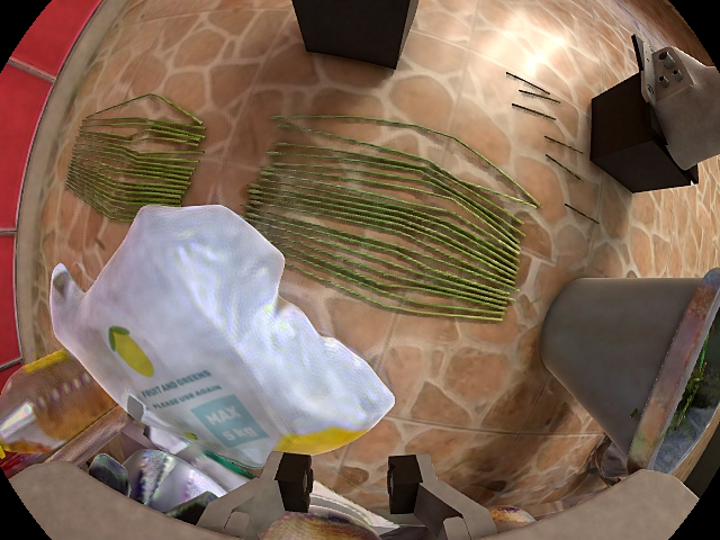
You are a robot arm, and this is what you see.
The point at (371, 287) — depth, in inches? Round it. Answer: Approximately 14 in.
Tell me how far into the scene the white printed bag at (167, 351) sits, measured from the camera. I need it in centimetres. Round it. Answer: Approximately 22 cm.
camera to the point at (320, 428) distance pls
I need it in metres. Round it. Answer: Approximately 0.25 m.
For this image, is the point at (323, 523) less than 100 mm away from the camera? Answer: No.
